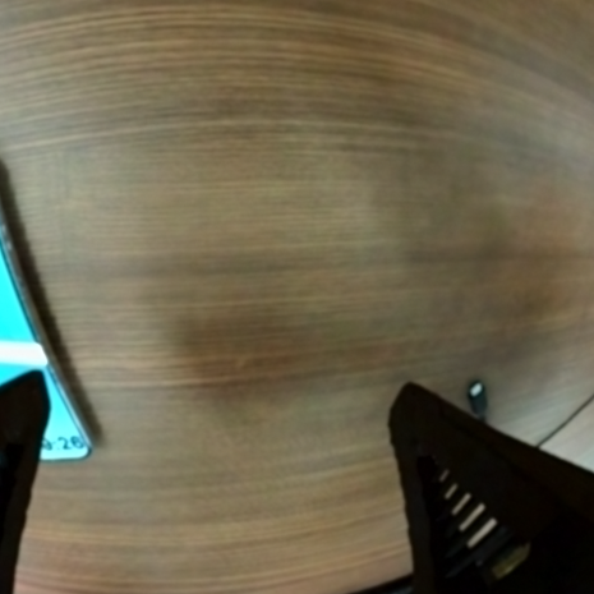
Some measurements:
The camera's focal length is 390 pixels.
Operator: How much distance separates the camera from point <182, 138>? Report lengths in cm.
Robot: 12.0 cm
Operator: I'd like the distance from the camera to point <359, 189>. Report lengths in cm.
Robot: 14.9 cm
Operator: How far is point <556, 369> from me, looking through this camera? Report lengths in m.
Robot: 0.266 m
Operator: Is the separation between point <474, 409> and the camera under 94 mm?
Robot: no
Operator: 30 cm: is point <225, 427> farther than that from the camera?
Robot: no
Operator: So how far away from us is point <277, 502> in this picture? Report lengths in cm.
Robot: 22.4 cm
